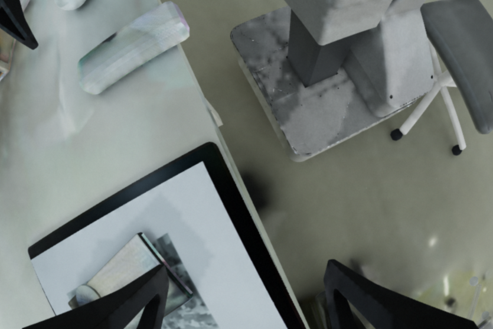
Please state the horizontal and vertical adjustment that aligns the gripper's axis with the case at 111,56.
(a) right by 13 cm; up by 12 cm
(b) left by 13 cm; down by 12 cm
(c) left by 13 cm; up by 12 cm
(d) right by 13 cm; down by 12 cm

c

What is the remaining forward travel for the fingers to reach the case at 111,56?
(a) 60 cm
(b) 28 cm
(c) 13 cm

c

I'd like to know the vertical offset, gripper frame, from my fingers' line to the spot at 56,37.
(a) up by 19 cm
(b) down by 19 cm

a

Which is closer to your fingertips, the spot at 134,279 or the spot at 117,98?
(a) the spot at 117,98
(b) the spot at 134,279

b

The spot at 56,37, left or right of the fingertips, and how much?
(a) right by 29 cm
(b) left by 29 cm

b

Along the tool's pointing axis, how far past the tip is the spot at 56,37?
(a) 10 cm
(b) 21 cm

b

